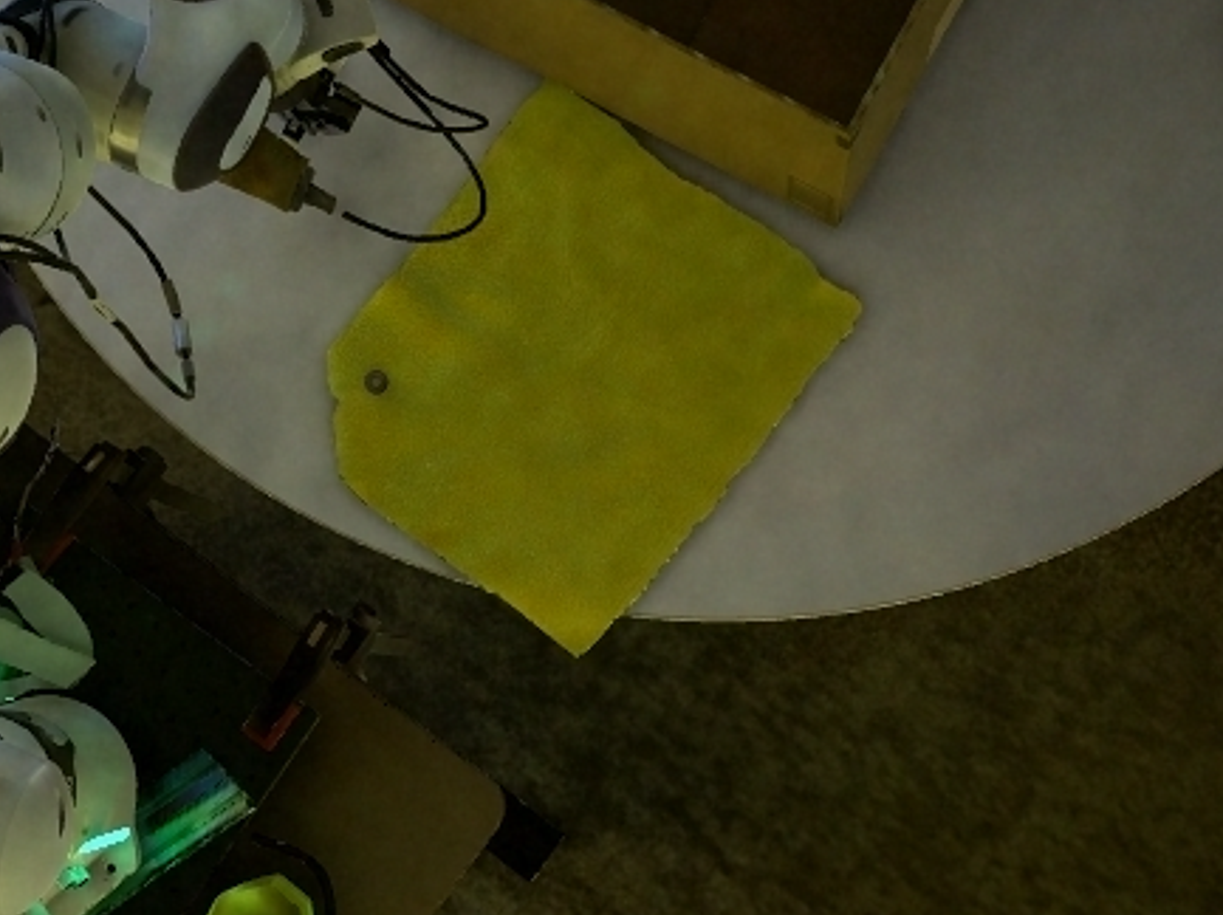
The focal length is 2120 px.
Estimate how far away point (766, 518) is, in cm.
165.0
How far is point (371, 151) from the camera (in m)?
1.729
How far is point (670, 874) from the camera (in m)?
2.313
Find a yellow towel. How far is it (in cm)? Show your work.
Location: (619, 425)
Endpoints: (429, 550), (704, 189)
Apparent size = √((704 − 429)² + (550 − 189)²) = 454 px
Physical size ≈ 36.0 cm
Distance from the camera = focal length × physical size / apparent size = 2120 × 36.0 / 454 = 168.1 cm
